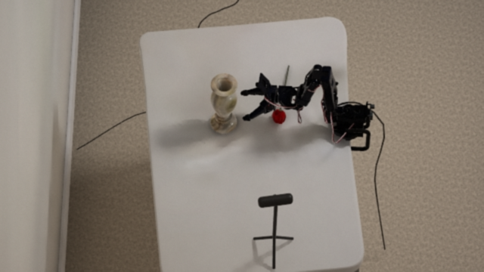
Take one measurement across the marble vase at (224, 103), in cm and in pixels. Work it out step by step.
True size ≈ 7.0 cm
Edges: (211, 103), (236, 103)
Size in pixels = 236 - 211 = 25 px
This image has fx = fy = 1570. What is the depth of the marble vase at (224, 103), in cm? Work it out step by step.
Depth = focal length * true size / size in pixels = 1570 * 7.0 / 25 = 439.6 cm
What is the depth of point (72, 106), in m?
5.319
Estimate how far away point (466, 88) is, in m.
5.432
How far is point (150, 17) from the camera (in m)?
5.580
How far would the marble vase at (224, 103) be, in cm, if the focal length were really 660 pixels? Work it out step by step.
Depth = focal length * true size / size in pixels = 660 * 7.0 / 25 = 184.8 cm
